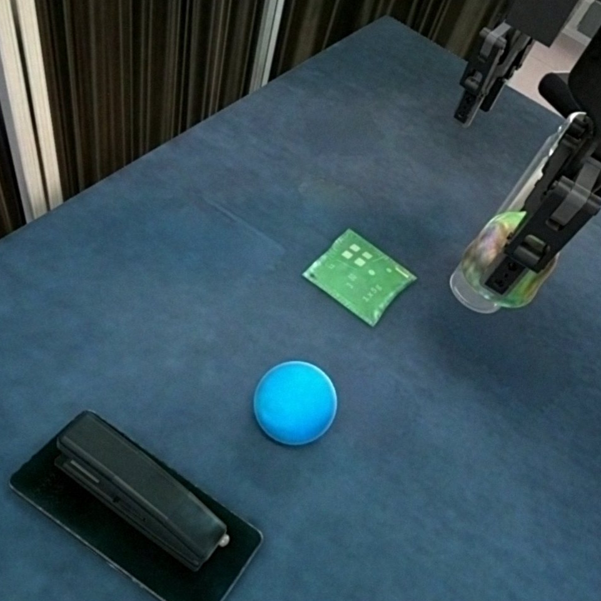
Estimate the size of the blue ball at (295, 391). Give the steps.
Physical span ≈ 6.2 cm
Edge pixels: (295, 361), (295, 444)
Span in the image = 444 − 361 = 83 px
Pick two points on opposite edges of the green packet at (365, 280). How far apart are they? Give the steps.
Physical span ≈ 8.5 cm
Edge pixels: (326, 251), (392, 300)
Span in the image = √((392 − 326)² + (300 − 251)²) = 82 px
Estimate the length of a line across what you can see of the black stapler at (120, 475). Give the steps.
Physical span ≈ 11.2 cm
Edge pixels: (63, 430), (214, 549)
Span in the image = √((214 − 63)² + (549 − 430)²) = 192 px
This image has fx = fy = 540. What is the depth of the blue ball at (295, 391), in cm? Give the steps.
Distance from the camera = focal length × physical span ÷ span in the image = 540 × 6.2 ÷ 83 = 40.3 cm
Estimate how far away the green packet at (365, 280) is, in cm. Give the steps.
Distance from the camera = focal length × physical span ÷ span in the image = 540 × 8.5 ÷ 82 = 56.0 cm
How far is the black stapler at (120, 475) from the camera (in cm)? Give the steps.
Distance from the camera = focal length × physical span ÷ span in the image = 540 × 11.2 ÷ 192 = 31.5 cm
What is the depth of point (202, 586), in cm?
34.6
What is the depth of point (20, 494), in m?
0.346
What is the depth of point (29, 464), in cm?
35.7
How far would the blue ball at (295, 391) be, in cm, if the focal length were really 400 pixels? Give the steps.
Distance from the camera = focal length × physical span ÷ span in the image = 400 × 6.2 ÷ 83 = 29.9 cm
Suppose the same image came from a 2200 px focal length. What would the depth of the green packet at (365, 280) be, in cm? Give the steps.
Distance from the camera = focal length × physical span ÷ span in the image = 2200 × 8.5 ÷ 82 = 228.0 cm
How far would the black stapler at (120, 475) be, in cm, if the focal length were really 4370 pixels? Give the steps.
Distance from the camera = focal length × physical span ÷ span in the image = 4370 × 11.2 ÷ 192 = 254.9 cm
